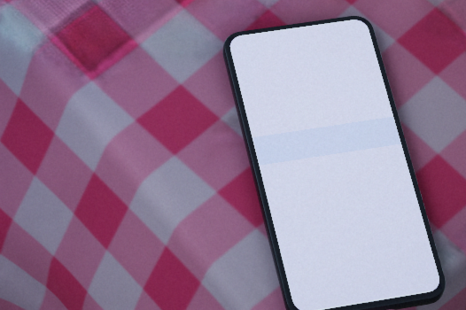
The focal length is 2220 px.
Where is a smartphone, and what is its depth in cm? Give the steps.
Location: (338, 202)
Opposite edges: (255, 187), (408, 149)
Size in the image = sqrt((408 - 255)^2 + (187 - 149)^2) = 158 px
Physical size ≈ 8.0 cm
Distance from the camera = focal length * physical size / size in the image = 2220 * 8.0 / 158 = 112.4 cm
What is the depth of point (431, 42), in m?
1.143
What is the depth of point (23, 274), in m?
1.186
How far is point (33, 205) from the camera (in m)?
1.153
